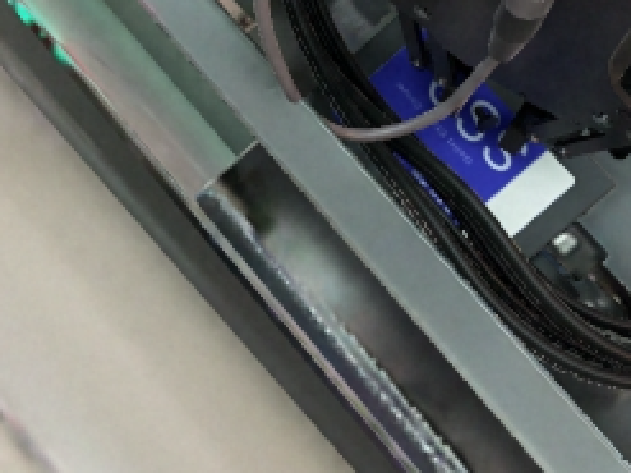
[INFO] depth margin the spot at pixel [588, 251] over the spot at pixel [591, 26]: 11 cm
[INFO] spatial distance the spot at pixel [111, 80] to the spot at pixel [445, 428]: 14 cm
[INFO] the spot at pixel [422, 287] observed depth: 21 cm
